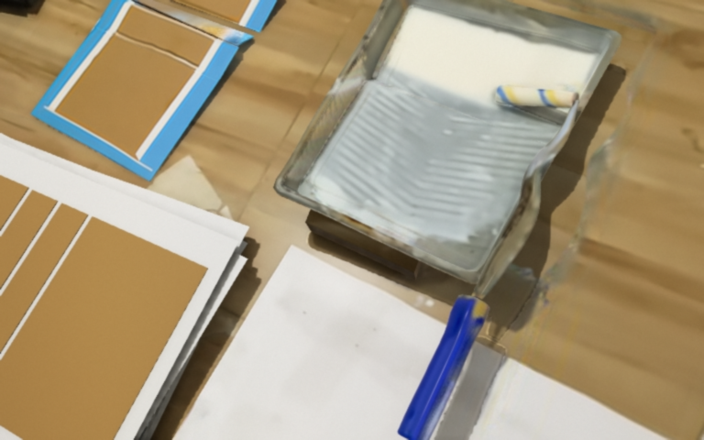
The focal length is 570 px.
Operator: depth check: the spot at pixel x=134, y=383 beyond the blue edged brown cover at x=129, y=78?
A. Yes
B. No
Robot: B.
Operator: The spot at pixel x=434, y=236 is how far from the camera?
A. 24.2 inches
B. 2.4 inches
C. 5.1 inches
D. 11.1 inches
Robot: A.
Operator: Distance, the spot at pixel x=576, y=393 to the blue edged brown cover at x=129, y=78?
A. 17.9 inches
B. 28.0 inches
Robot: B.
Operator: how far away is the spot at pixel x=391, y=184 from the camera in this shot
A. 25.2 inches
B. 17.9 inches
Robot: A.
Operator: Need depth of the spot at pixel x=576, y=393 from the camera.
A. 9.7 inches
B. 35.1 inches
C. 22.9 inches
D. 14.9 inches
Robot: C.
